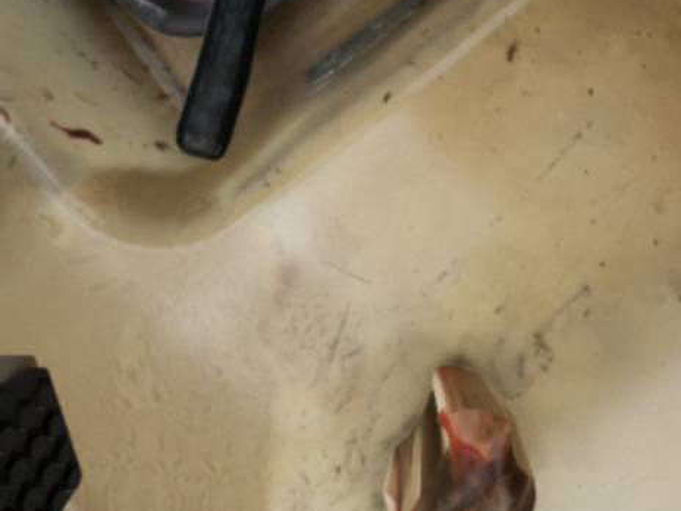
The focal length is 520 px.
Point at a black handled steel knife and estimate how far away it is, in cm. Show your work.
Position in the image: (212, 71)
Opposite edges: (195, 63), (249, 79)
Apparent size = √((249 - 195)² + (79 - 63)²) = 56 px
Physical size ≈ 2.6 cm
Depth = focal length · physical size / apparent size = 520 · 2.6 / 56 = 24.1 cm
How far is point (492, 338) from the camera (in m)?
0.265
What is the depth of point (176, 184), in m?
0.289
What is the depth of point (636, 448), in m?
0.276
